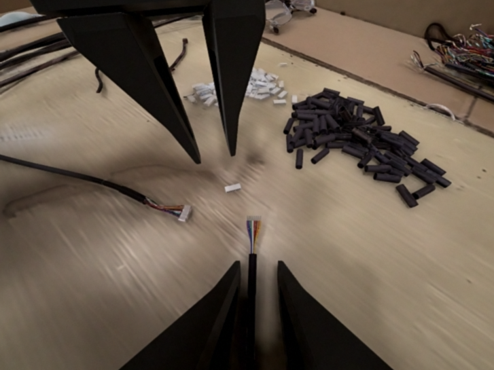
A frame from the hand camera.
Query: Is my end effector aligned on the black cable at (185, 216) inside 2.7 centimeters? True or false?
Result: False.
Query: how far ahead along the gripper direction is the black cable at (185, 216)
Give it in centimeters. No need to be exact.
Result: 3 centimeters.
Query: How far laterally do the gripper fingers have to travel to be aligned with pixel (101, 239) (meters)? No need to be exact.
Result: 0.12 meters left.
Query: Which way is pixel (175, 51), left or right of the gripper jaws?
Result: Left.
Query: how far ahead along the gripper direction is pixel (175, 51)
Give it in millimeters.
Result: 254 millimeters.
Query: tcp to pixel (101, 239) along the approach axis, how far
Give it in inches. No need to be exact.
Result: 1 inch.
